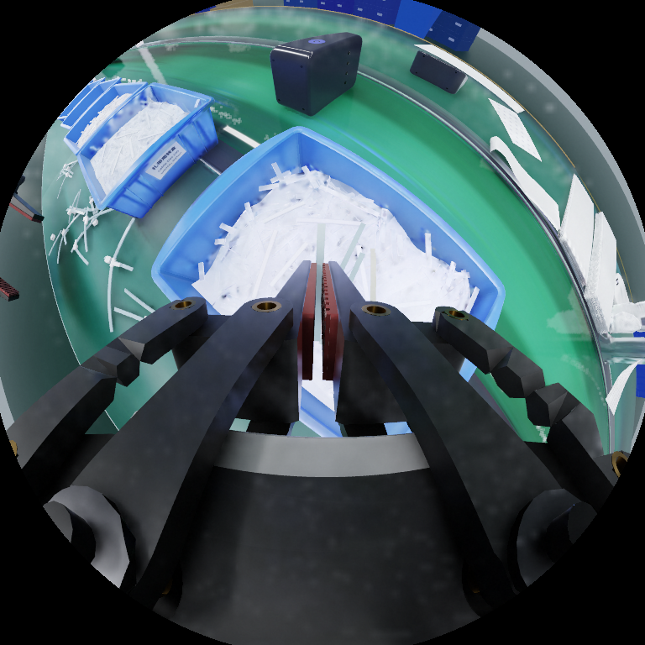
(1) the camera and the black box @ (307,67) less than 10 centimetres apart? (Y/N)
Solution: N
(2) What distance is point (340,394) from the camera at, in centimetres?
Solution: 4.9 centimetres, roughly.
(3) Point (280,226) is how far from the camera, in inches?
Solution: 7.1 inches, roughly.
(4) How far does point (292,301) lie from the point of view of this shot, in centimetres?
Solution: Looks like 6.1 centimetres.
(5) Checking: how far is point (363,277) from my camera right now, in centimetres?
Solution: Somewhere near 17.7 centimetres.
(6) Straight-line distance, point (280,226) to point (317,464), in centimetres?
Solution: Estimated: 19.1 centimetres.
